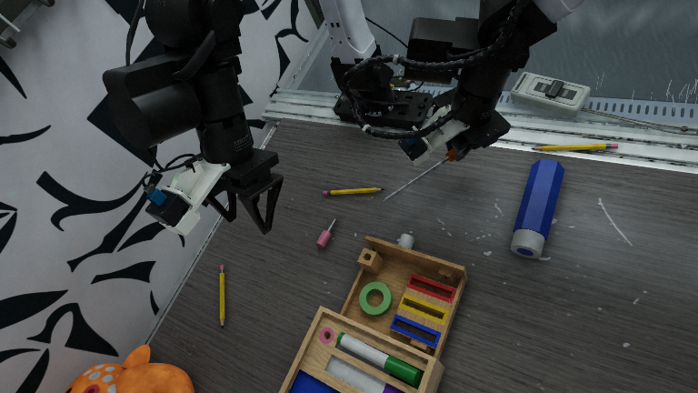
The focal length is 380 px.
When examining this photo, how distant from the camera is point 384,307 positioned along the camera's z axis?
0.561 meters

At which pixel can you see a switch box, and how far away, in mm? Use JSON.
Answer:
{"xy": [537, 87], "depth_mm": 654}

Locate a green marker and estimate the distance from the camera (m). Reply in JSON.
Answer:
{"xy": [384, 362], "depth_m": 0.470}

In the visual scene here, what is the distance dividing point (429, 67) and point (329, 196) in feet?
1.181

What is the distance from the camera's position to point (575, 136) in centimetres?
62.9

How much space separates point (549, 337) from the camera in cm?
49.5

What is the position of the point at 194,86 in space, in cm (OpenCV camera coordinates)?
(-15.3, -10.8, 37.8)

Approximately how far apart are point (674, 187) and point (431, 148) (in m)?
0.347

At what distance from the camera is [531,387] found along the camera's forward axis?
1.560ft

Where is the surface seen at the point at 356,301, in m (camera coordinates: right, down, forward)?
(0.012, 0.163, 0.594)

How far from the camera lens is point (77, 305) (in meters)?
0.641

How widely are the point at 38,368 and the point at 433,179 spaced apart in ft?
2.344

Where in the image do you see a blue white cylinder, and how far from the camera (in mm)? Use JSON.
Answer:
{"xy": [533, 241], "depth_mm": 524}

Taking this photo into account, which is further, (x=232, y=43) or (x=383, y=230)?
(x=383, y=230)

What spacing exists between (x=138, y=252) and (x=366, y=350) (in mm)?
487

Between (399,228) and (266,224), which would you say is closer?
(266,224)

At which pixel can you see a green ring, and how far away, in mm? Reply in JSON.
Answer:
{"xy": [374, 287], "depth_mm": 582}

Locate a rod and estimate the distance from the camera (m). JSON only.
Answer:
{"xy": [450, 153], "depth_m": 0.609}

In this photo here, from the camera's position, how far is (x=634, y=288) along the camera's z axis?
1.610 ft

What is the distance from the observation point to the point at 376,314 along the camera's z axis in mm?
560

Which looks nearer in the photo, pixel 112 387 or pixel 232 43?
pixel 232 43

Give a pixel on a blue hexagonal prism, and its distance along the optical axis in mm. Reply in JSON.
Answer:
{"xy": [530, 216], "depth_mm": 541}

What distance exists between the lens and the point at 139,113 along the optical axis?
1.096ft
